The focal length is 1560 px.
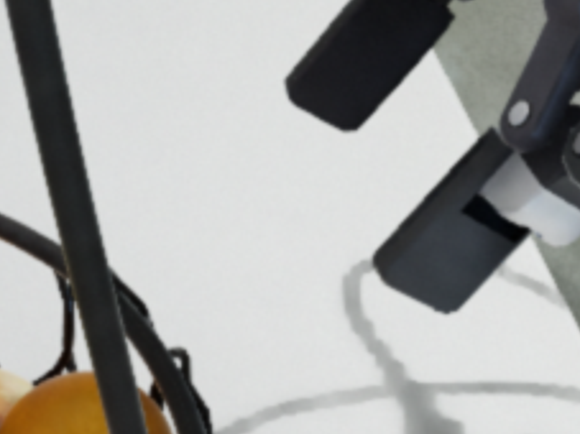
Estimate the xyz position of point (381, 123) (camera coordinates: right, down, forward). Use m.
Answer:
(0.040, -0.040, 0.673)

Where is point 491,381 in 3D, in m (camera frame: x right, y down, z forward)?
(0.070, 0.057, 0.548)

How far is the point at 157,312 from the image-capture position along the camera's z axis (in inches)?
22.89

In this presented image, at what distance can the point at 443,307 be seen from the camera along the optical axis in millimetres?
312

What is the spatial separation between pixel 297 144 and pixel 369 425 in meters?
0.17

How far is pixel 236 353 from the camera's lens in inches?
22.16

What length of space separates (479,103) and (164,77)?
5.039 ft

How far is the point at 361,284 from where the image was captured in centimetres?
59.1

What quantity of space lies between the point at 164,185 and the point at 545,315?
16.7 centimetres

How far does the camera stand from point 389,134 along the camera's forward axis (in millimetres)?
667

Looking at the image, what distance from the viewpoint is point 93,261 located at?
10.59 inches

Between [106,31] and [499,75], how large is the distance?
1.57 meters

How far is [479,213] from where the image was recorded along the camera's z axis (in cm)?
30.6

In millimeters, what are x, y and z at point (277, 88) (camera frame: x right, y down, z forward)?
(-6, -58, 698)

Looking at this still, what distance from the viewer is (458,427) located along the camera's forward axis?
1.745 ft

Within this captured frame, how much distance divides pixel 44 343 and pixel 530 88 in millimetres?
320

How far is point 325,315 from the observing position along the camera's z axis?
0.58 meters
